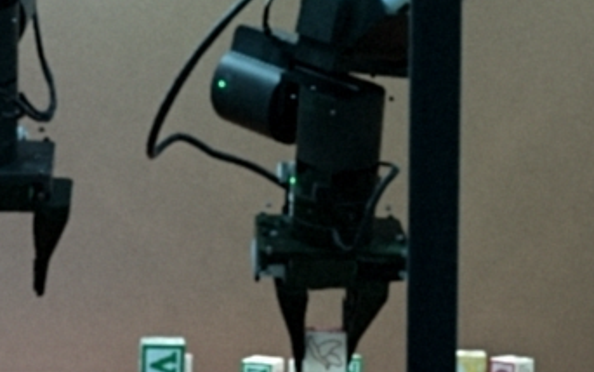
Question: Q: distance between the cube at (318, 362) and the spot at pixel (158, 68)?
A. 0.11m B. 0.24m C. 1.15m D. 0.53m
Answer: D

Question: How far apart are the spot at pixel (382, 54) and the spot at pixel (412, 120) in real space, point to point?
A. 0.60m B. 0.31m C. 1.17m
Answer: B

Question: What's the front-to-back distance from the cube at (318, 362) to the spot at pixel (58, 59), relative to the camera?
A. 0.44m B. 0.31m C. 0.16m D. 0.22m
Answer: A

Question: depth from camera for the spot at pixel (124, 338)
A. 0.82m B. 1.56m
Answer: B

